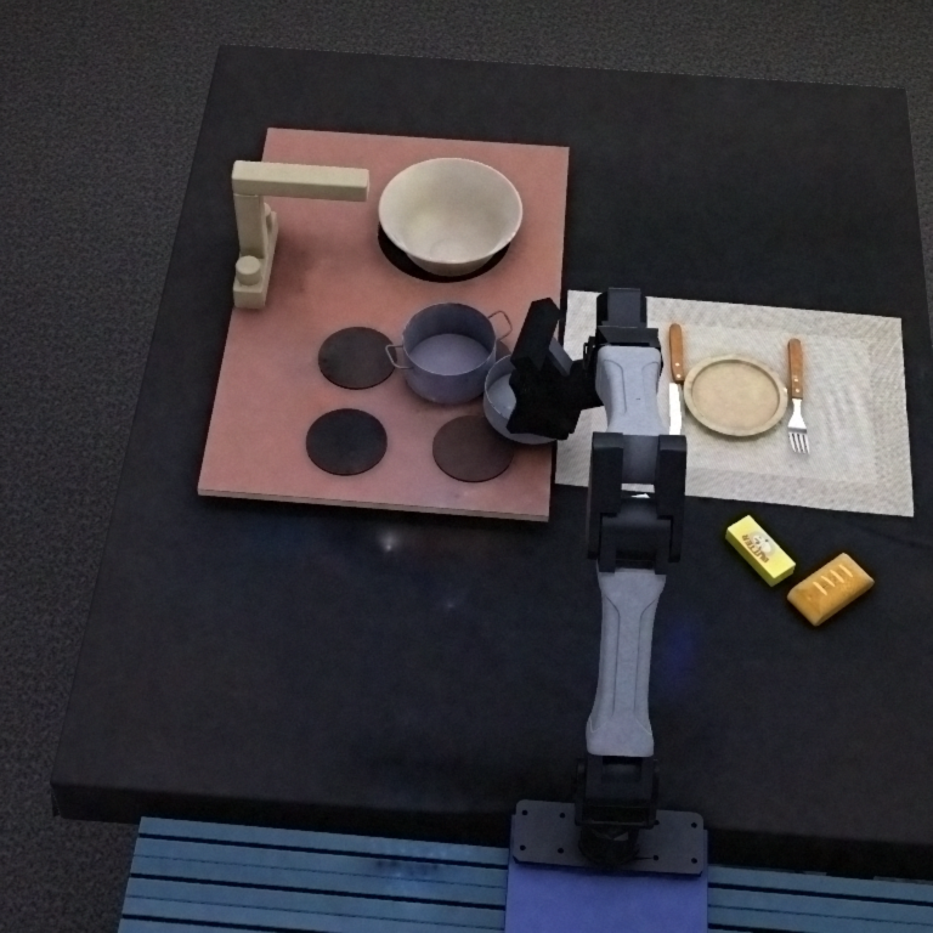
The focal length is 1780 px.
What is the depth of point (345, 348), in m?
2.21
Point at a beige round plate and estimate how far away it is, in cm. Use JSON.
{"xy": [721, 390], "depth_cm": 223.1}
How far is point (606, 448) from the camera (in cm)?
168.9
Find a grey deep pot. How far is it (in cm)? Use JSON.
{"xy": [450, 357], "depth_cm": 220.5}
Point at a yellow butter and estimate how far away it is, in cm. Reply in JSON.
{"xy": [752, 549], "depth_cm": 207.9}
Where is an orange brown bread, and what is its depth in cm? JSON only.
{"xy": [809, 600], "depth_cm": 203.4}
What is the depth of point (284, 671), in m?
2.00
